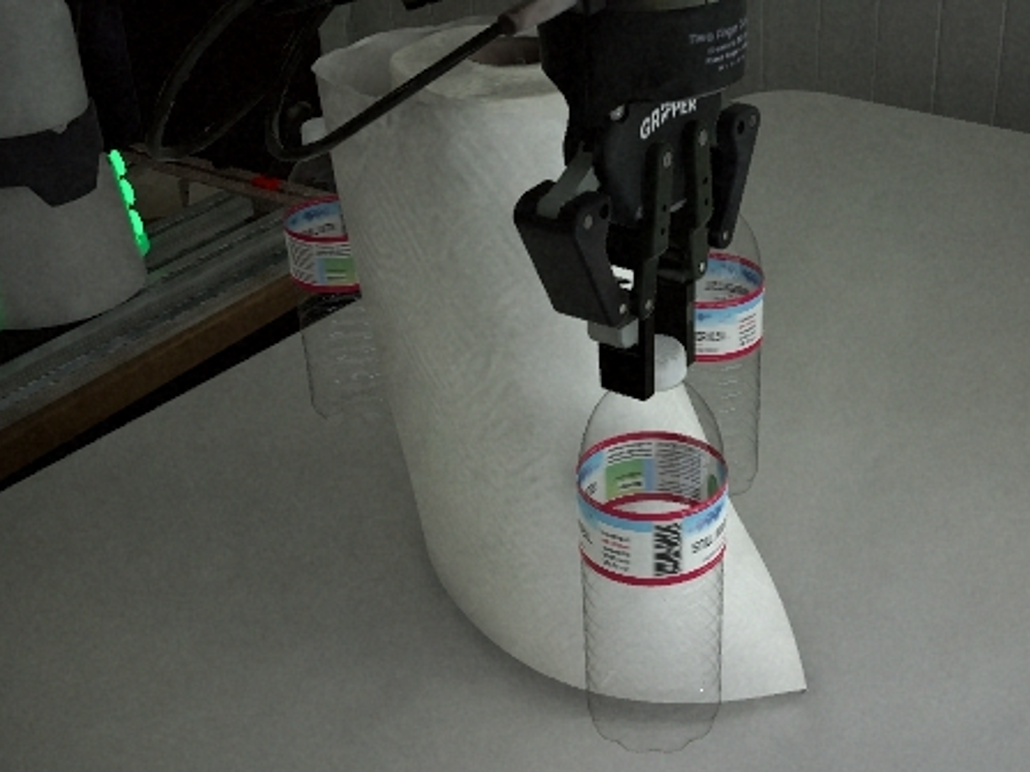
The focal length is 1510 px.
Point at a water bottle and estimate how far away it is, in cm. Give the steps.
Pixel: (662, 706)
Edges: (581, 565), (723, 565)
Size in pixels = 723 - 581 = 142 px
Actual size ≈ 6.1 cm
Depth = focal length * actual size / size in pixels = 1510 * 6.1 / 142 = 64.9 cm
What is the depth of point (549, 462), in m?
0.699
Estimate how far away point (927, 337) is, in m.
1.078
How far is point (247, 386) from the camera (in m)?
1.023
